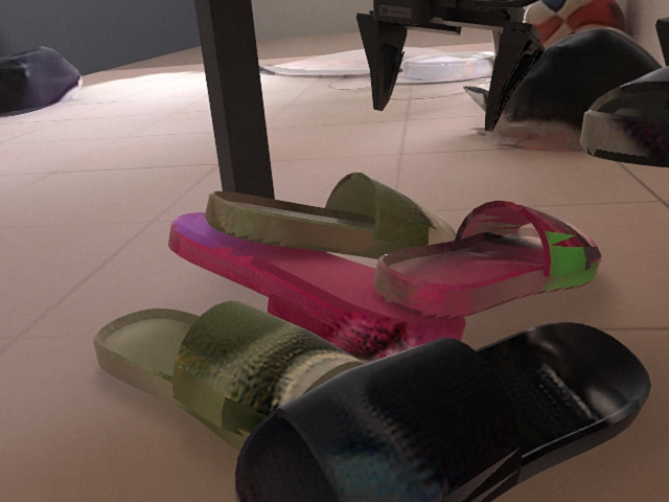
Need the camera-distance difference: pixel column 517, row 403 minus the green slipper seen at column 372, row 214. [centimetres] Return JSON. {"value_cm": -26.5}
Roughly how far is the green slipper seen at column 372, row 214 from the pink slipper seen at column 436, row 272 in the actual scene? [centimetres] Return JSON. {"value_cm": 17.3}
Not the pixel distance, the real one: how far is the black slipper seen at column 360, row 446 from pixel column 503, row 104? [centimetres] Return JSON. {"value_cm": 35.3}
